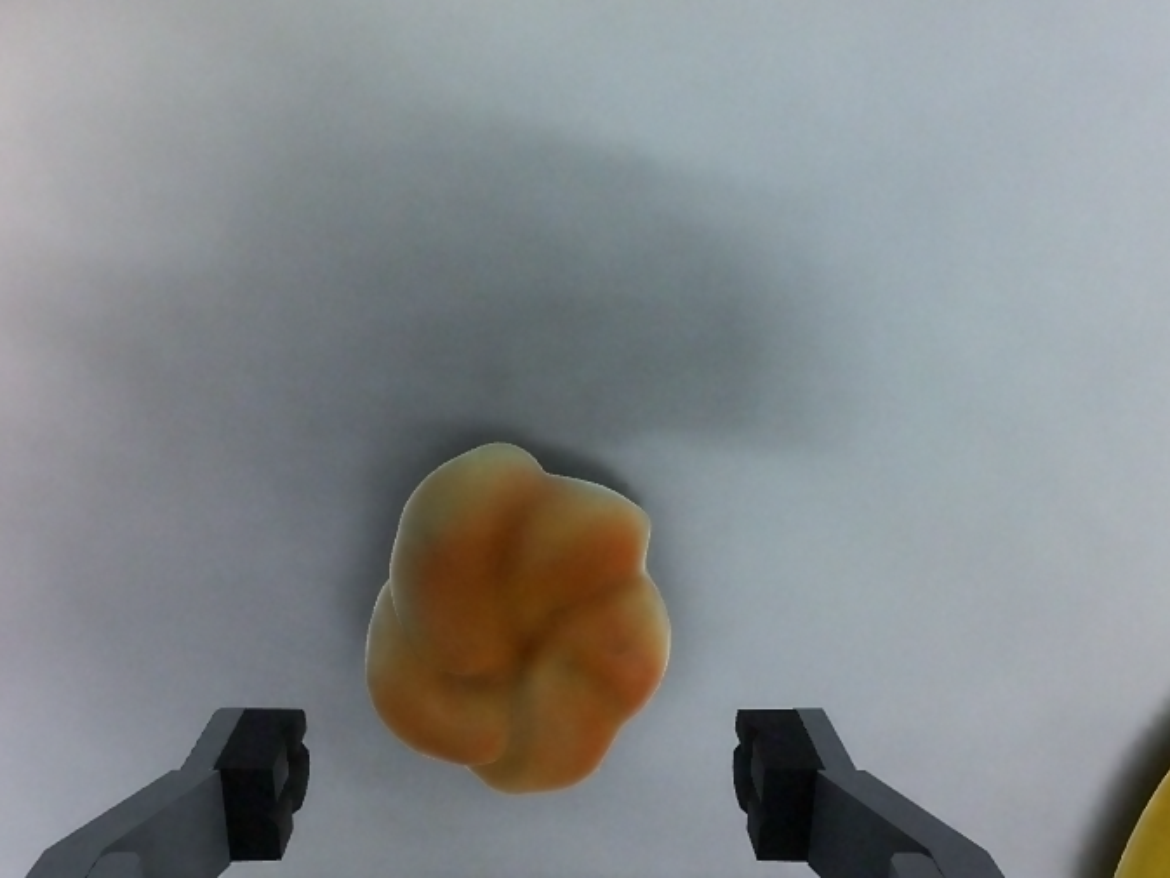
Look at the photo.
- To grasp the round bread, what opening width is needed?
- 84 mm
